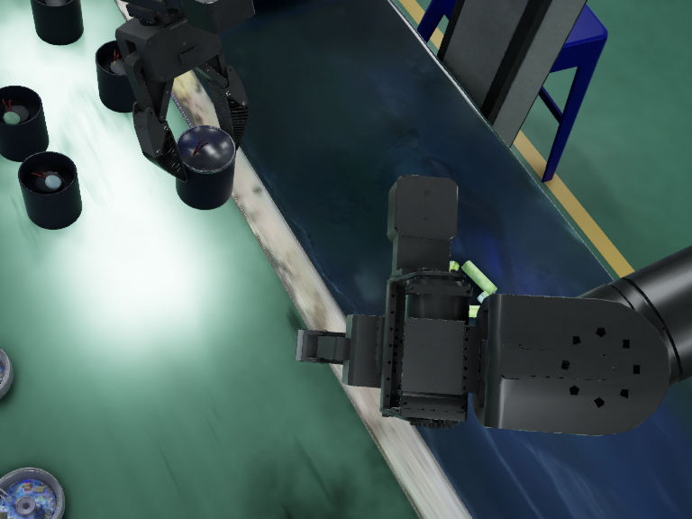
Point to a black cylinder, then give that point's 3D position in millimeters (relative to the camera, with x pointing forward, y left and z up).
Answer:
(210, 188), at (880, 143, 75)

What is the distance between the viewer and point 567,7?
109.9cm

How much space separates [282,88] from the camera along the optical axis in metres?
1.15

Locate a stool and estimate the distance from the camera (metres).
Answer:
[586, 31], 1.776 metres

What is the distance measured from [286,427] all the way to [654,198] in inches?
63.36

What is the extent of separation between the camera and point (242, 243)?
1.01 metres

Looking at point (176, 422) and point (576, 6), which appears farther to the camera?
point (576, 6)

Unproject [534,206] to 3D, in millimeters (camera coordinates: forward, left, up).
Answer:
(1112, -252, 70)

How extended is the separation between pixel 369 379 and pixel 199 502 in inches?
12.14

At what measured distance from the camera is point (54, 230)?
38.26 inches

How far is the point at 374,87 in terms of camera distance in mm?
1177

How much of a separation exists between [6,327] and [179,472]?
0.815ft

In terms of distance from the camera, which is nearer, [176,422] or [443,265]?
[443,265]

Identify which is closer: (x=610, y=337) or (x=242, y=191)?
(x=610, y=337)

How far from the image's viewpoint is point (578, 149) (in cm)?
224.7

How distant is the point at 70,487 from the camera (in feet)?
2.69

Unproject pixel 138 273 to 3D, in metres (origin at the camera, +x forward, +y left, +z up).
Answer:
(0.961, 0.239, -0.016)

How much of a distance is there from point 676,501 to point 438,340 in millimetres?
549

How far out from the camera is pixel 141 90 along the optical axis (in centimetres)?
78.9
